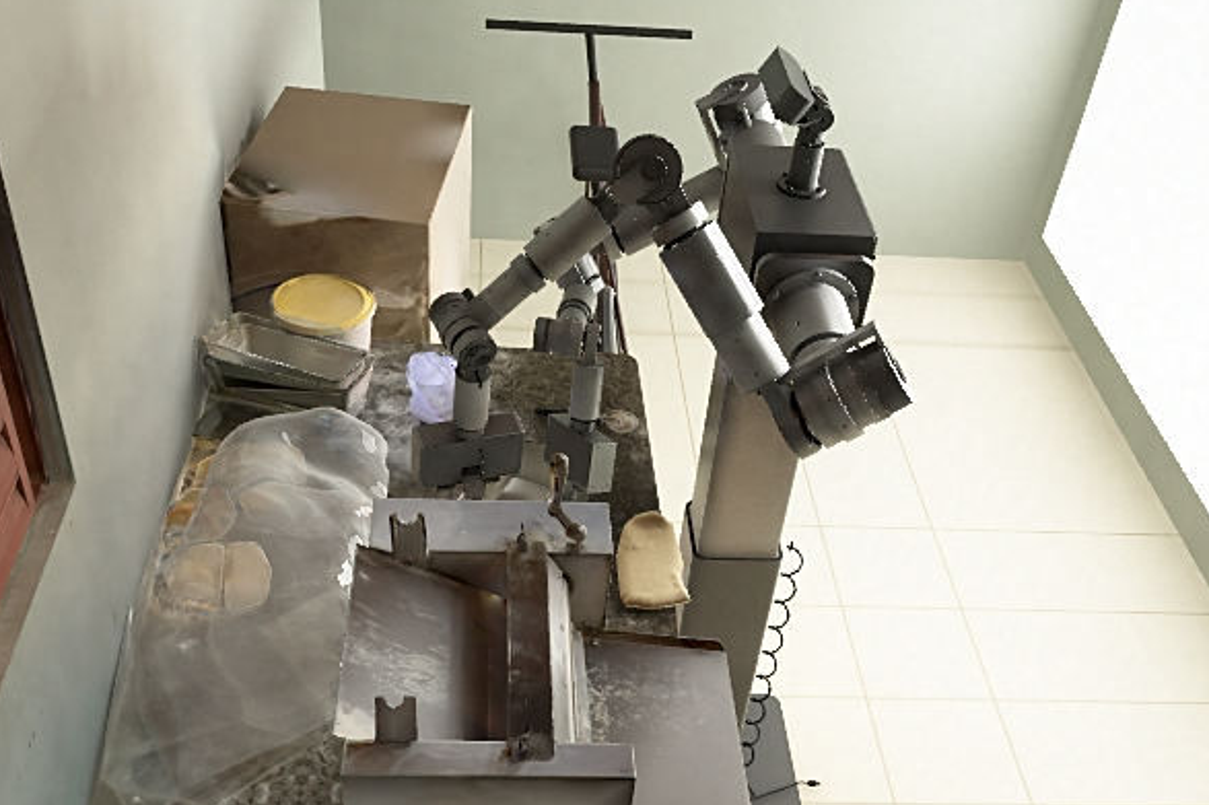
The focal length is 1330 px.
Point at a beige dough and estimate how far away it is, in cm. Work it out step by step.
Location: (645, 581)
Opposite edges: (618, 566), (681, 554)
Apparent span = sqrt((681 - 618)^2 + (566 - 554)^2) = 64 px
Real span: about 11.2 cm
Depth = focal length * real span / apparent span = 1330 * 11.2 / 64 = 232.7 cm
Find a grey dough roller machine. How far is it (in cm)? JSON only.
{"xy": [532, 684], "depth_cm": 149.0}
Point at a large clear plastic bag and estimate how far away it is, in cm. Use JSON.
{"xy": [270, 548], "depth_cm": 199.9}
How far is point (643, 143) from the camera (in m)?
1.56
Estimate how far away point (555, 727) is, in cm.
144.7
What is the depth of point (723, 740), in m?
1.67
